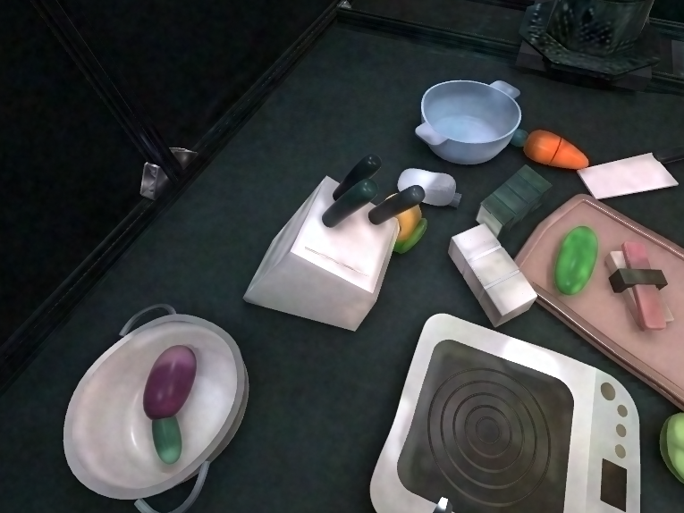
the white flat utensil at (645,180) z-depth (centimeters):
41
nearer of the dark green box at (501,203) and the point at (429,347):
point at (429,347)
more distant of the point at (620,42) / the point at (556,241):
point at (620,42)
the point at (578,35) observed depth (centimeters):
48
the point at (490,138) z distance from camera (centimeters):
47
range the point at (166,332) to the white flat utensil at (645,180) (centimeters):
54
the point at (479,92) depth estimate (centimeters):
47
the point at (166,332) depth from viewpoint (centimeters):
35
